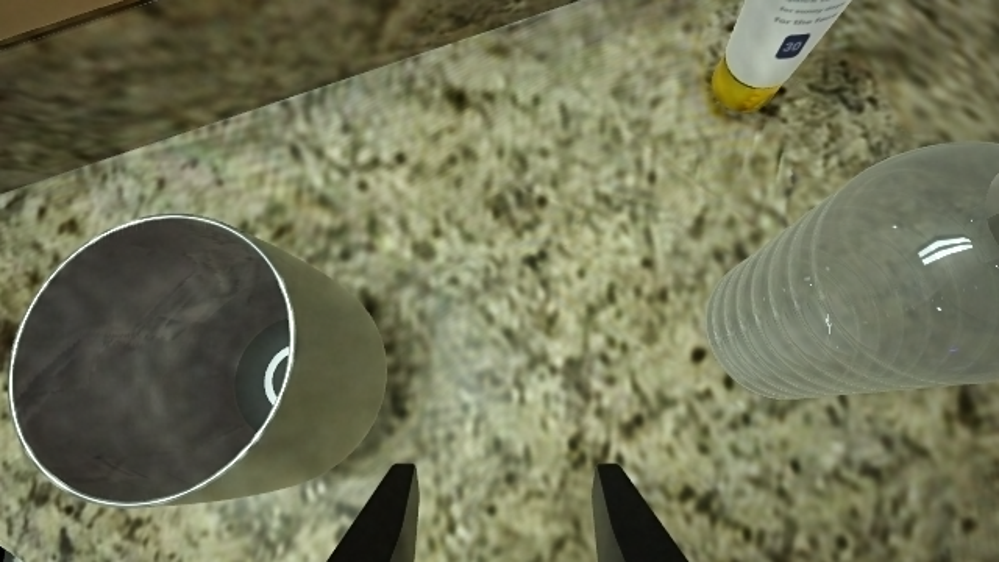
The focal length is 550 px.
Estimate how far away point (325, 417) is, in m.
0.170
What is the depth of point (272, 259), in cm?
15.4
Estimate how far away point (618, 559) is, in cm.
8.3
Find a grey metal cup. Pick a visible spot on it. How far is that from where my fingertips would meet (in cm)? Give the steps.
Where the fingertips would meet: at (505, 480), depth ≈ 10.4 cm
Grey metal cup: at (261, 339), depth ≈ 24.7 cm
Forward = object depth - fingertip depth = 24.7 - 10.4 = 14.3 cm
Right of the fingertips ≈ -10.7 cm
Down from the fingertips ≈ -1.1 cm
Total distance = sqrt(forward^2 + right^2 + down^2) = sqrt(14.3^2 + (-10.7)^2 + (-1.1)^2) = 17.9 cm
